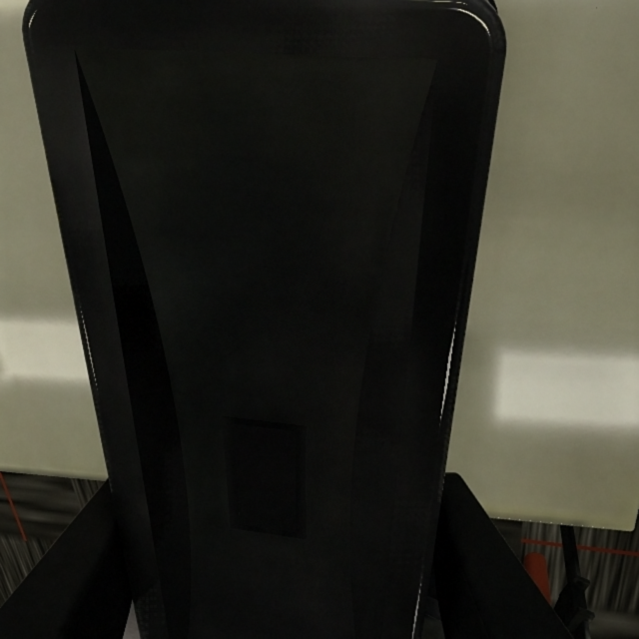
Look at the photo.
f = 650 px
Prompt: How far does the spot at pixel (99, 278) lie from the point of view of this shot?
A: 34.0 cm
B: 16.2 cm
C: 71.0 cm
D: 7.8 cm
Response: D

Prompt: How far does the spot at pixel (319, 580) lie from the point of view of this shot?
A: 9.9 cm
B: 4.7 cm
C: 2.2 cm
Response: A

Prompt: How far does the spot at pixel (126, 338) lie from the point of view of this shot?
A: 15.7 cm
B: 8.2 cm
Response: B

Prompt: How far does the spot at pixel (267, 239) lie from the point of view of this shot?
A: 2.4 cm
B: 7.2 cm
C: 4.1 cm
Response: B

Prompt: How far does the spot at pixel (483, 592) lie from the point of view of this shot?
A: 18.4 cm
B: 8.9 cm
Response: B

Prompt: How far does the spot at pixel (302, 467) lie from the point of view of this shot?
A: 8.8 cm
B: 4.8 cm
C: 1.4 cm
D: 2.6 cm
Response: A

